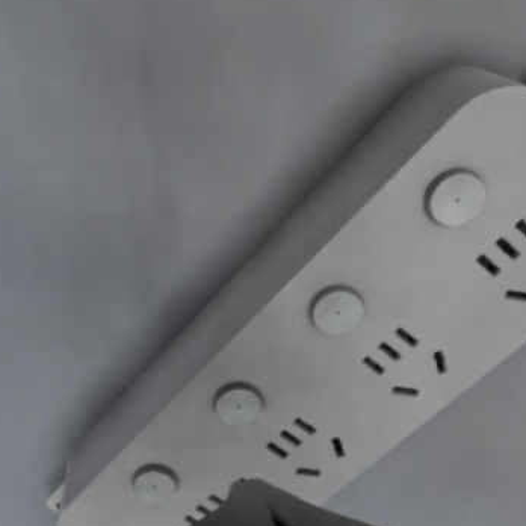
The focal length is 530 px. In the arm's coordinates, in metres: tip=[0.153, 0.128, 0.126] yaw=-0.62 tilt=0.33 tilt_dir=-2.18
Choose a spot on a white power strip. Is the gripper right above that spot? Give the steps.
White power strip: pixel (513, 235)
Spot straight below the gripper: (237, 406)
Offset right in the picture ≈ 0.071 m
Offset up in the picture ≈ 0.056 m
Picture right, in the arm's axes = (cos(yaw), sin(yaw)) = (cos(-0.62), sin(-0.62)) = (0.814, -0.581)
Picture up, in the arm's axes = (-sin(yaw), cos(yaw)) = (0.581, 0.814)
Move = offset right × picture right + offset up × picture up = 0.071 × (0.814, -0.581) + 0.056 × (0.581, 0.814) = (0.090, 0.004) m
Goal = tip + move = (0.153, 0.128) + (0.090, 0.004) = (0.243, 0.132) m
Length of the move = √(0.090² + 0.004²) = 0.090 m
Lined up (within 0.02 m)? 0.090 ≥ 0.02, so no
